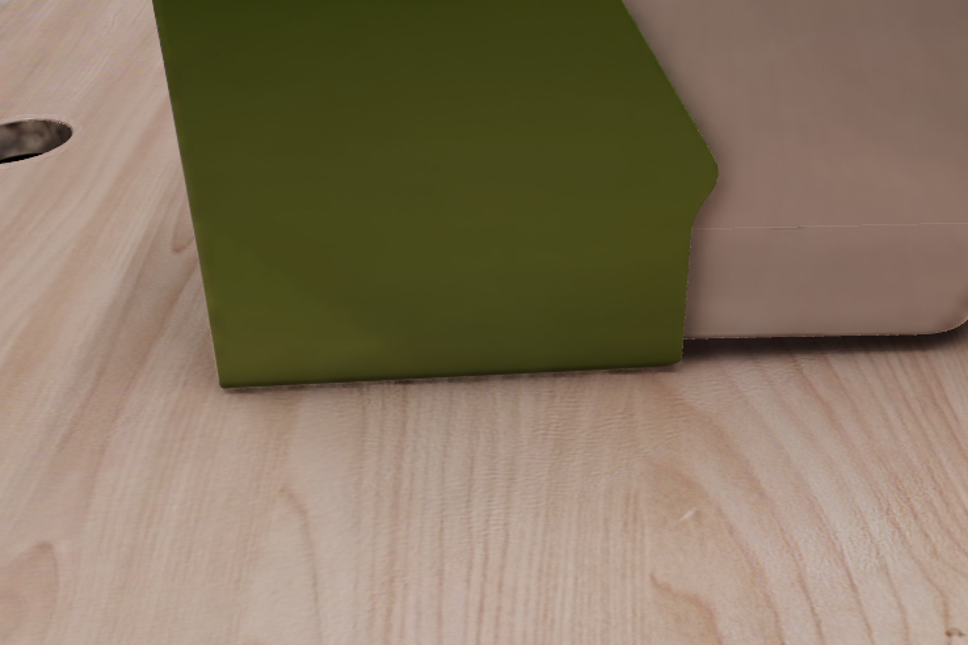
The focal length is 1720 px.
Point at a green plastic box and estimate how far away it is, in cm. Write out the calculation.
Pixel: (379, 154)
Edges: (177, 141), (680, 99)
Size in pixels = √((680 − 177)² + (141 − 99)²) = 505 px
Actual size ≈ 14.1 cm
Distance from the camera = focal length × actual size / size in pixels = 1720 × 14.1 / 505 = 48.0 cm
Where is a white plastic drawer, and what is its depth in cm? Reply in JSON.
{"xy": [849, 76], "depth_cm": 46.6}
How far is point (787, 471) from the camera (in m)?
0.449
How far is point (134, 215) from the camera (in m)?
0.645
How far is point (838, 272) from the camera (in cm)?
49.0
